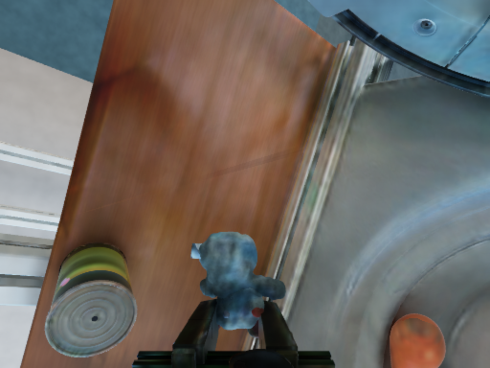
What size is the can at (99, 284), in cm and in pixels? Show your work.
True size ~ 6.8 cm
Edge pixels: (80, 357), (111, 244)
Size in the image = sqrt((111 - 80)**2 + (357 - 244)**2) = 117 px
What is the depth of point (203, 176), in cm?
22.3
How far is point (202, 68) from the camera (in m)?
0.208
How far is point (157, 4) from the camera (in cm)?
18.6
